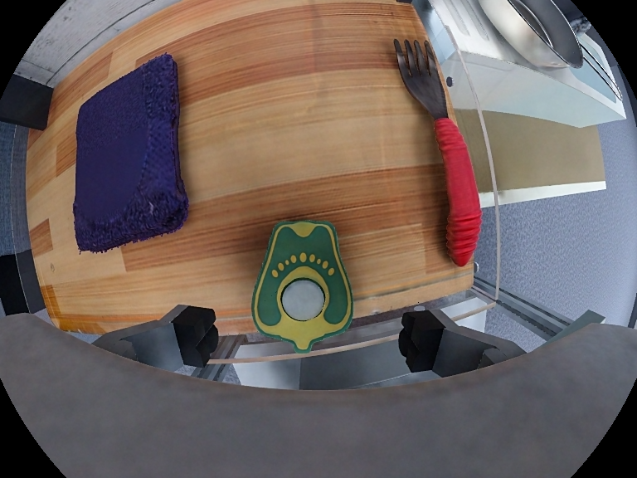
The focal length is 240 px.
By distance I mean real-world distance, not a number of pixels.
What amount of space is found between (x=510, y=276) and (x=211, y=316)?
3.102ft

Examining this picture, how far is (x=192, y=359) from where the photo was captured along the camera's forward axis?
6.8 cm

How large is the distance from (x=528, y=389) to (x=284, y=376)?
562 mm

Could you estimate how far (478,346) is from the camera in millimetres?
55

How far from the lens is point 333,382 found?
348mm

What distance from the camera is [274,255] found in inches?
4.01

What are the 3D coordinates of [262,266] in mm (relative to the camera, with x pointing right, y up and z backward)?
(-24, -12, -101)

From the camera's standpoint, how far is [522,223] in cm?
63.9

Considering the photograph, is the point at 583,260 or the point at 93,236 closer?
the point at 93,236

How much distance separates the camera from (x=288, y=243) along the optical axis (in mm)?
103

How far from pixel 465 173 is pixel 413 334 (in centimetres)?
8.2

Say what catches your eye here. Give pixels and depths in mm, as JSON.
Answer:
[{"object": "purple folded cloth", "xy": [128, 136], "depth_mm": 99}, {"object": "fork", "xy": [427, 85], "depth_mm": 106}, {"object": "white cupboard", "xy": [561, 191], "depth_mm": 193}, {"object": "green toy", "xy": [313, 308], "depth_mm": 102}]

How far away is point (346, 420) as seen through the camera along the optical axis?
0.026 metres

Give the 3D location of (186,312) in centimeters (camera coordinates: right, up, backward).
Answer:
(-4.7, -2.6, -7.4)

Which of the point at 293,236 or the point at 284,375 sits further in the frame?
the point at 284,375

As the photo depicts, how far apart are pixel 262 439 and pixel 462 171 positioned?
12.5 cm

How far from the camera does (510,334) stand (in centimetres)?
70.2

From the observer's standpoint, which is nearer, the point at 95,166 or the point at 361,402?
the point at 361,402
